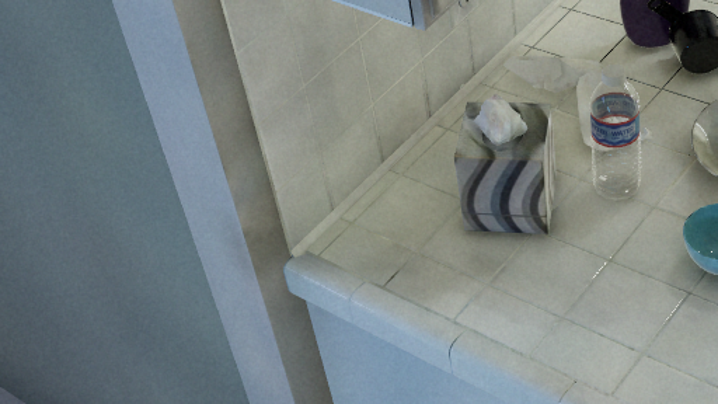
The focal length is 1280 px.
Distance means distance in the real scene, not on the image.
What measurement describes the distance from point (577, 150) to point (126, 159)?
0.619 metres

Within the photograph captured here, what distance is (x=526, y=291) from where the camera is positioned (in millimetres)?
1600

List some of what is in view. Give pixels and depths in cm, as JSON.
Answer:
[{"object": "clear water bottle", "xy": [613, 164], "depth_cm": 164.5}, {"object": "striped tissue box", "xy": [501, 177], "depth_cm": 161.4}, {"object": "black scooper", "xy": [696, 48], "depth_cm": 182.0}]

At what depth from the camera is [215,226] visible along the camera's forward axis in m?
1.656

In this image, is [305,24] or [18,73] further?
[18,73]

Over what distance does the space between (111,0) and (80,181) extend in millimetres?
451

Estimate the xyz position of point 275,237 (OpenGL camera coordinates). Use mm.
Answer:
(-109, -47, -1671)

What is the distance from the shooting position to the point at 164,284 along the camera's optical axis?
1.893 meters

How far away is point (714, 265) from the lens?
1527 millimetres

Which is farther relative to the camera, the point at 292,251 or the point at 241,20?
the point at 292,251

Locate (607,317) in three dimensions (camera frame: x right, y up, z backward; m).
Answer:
(0.302, -0.140, -1.548)

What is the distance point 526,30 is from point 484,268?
1.679 ft

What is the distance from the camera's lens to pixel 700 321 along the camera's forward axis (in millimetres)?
1520

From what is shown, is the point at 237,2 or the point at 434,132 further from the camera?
the point at 434,132

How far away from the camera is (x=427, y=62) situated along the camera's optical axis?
180.8cm

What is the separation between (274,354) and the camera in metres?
1.784

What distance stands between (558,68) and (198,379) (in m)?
0.754

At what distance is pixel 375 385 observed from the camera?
5.827 ft
